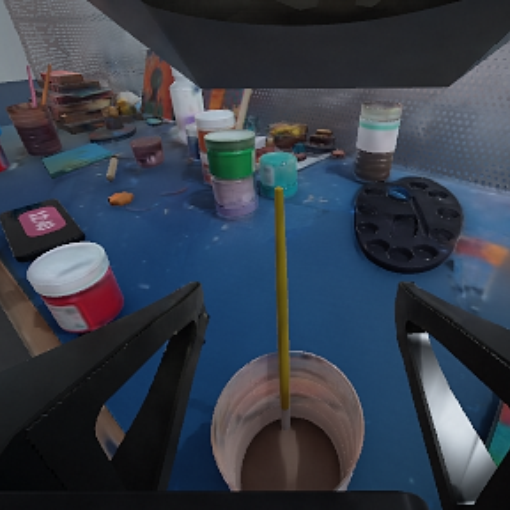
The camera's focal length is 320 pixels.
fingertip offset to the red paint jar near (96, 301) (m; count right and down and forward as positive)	[-0.17, +0.10, +0.12]
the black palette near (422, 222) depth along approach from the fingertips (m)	0.29
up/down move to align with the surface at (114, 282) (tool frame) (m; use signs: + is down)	+0.10
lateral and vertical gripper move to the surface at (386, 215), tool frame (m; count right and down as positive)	[+0.12, +0.10]
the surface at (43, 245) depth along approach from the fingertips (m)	0.24
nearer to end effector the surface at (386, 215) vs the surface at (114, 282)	surface at (114, 282)
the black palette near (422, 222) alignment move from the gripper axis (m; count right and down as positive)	[+0.17, +0.11]
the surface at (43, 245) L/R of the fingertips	left
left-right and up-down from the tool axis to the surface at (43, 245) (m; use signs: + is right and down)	[-0.30, +0.12]
